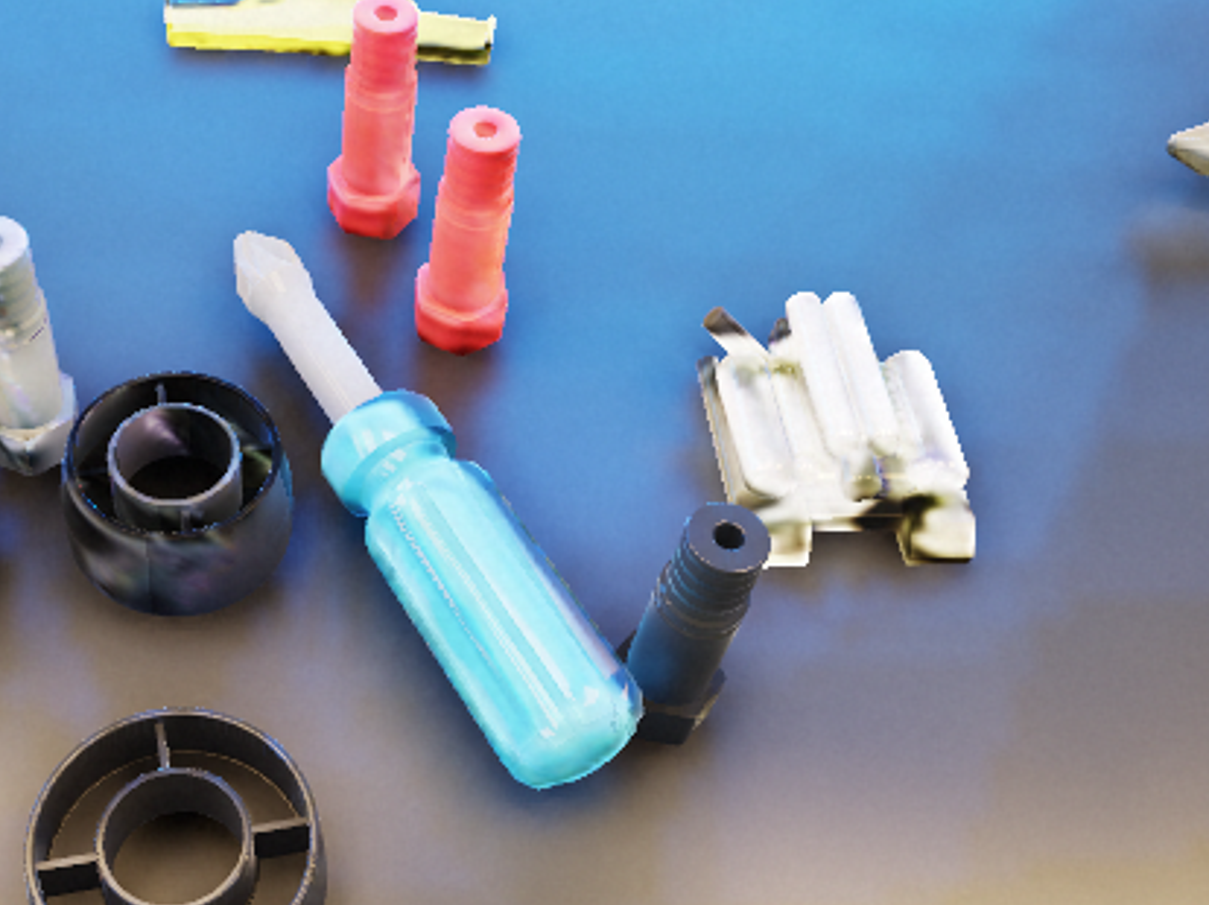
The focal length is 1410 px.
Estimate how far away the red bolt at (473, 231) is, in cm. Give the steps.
Actual span ≈ 1.5 cm
Edges: (432, 228), (507, 234)
Span in pixels = √((507 − 432)² + (234 − 228)²) = 75 px
Depth = focal length × actual span / span in pixels = 1410 × 1.5 / 75 = 28.2 cm
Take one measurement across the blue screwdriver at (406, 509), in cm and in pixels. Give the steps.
Actual span ≈ 2.4 cm
Edges: (365, 537), (474, 464)
Span in pixels = √((474 − 365)² + (537 − 464)²) = 131 px
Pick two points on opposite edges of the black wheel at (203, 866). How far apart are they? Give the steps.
Actual span ≈ 4.4 cm
Edges: (26, 892), (323, 850)
Span in pixels = √((323 − 26)² + (892 − 850)²) = 300 px
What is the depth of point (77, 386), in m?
0.29
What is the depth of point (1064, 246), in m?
0.34
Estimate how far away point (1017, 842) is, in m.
0.25
